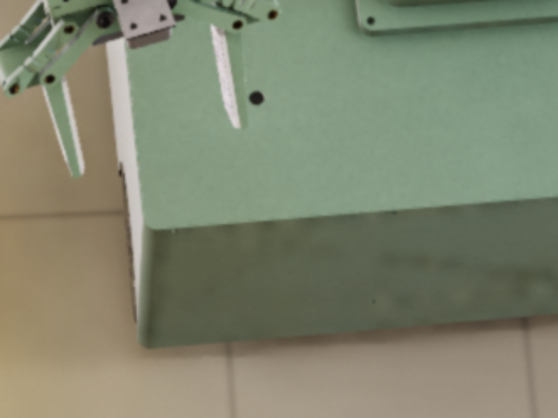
Q1. Check: point (481, 155) nearer than 3.5 m to camera?
A1. Yes

Q2. Check: point (499, 297) nearer than 4 m to camera?
A2. Yes

Q3. Check: point (10, 410) nearer than 6 m to camera?
A3. Yes

Q4. Check: point (503, 132) nearer than 2 m to camera?
A4. No

Q5. Check: point (221, 135) nearer than 1 m to camera?
A5. No

